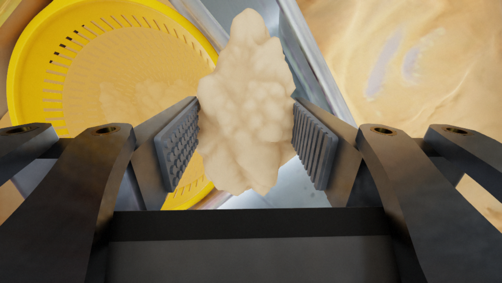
Work out how much the end effector should move sideways and vertically to point at the yellow plastic strainer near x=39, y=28. Answer in m. Number only. Count right and up as positive.
Answer: -0.19, 0.05
Compute the distance along the gripper's forward axis from the finger tips to the yellow plastic strainer. Answer in m. Number only.
Answer: 0.10
